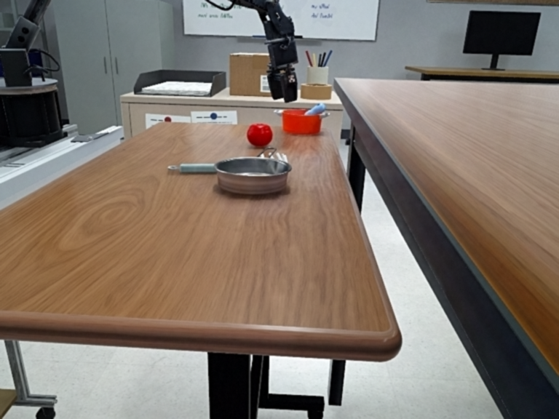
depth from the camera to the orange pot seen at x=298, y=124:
88.4 cm
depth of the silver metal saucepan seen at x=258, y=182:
51.6 cm
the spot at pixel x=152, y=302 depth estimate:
30.7 cm
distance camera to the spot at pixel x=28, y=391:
105.6 cm
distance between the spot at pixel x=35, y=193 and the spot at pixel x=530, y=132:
55.2 cm
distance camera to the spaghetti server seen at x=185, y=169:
60.4 cm
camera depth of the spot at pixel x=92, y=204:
48.4 cm
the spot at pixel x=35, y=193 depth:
51.4 cm
